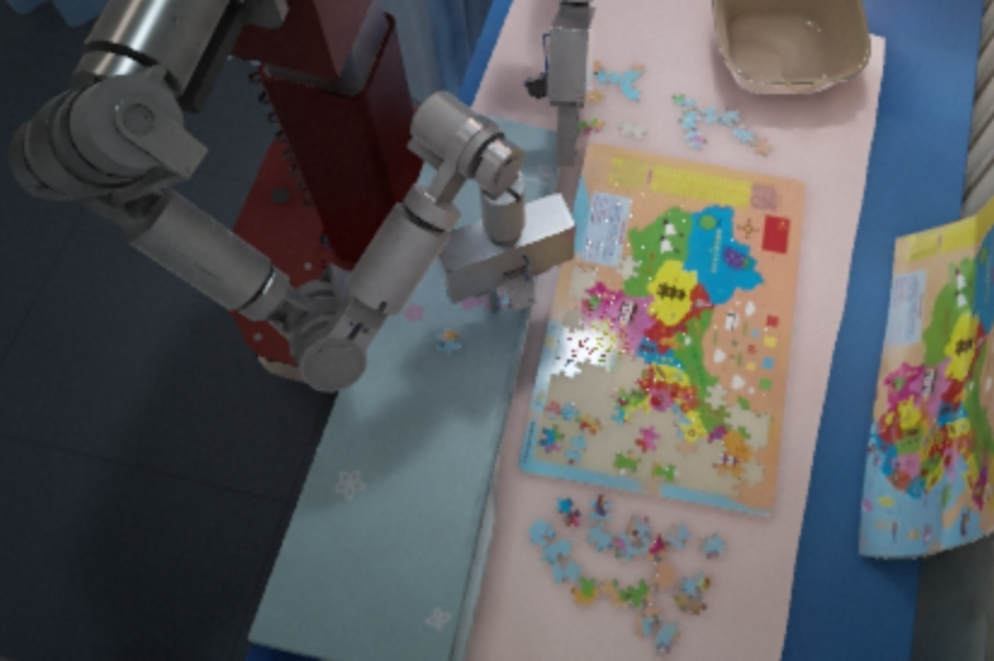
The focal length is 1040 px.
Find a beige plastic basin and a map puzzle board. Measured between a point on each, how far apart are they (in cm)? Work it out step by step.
Beige plastic basin: pixel (826, 32), depth ≈ 150.6 cm
Map puzzle board: pixel (664, 266), depth ≈ 132.4 cm
Offset across the image ≈ 40.8 cm
Depth offset = 150.6 - 132.4 = 18.2 cm
Distance = √(offset across the image² + depth offset²) = √(40.8² + 18.2²) = 44.7 cm
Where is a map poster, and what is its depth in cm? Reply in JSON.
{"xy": [956, 319], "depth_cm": 124.0}
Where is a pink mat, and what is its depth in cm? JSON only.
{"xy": [739, 604], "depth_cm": 115.4}
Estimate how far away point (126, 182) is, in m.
0.834
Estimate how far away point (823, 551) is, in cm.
118.9
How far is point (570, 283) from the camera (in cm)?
130.5
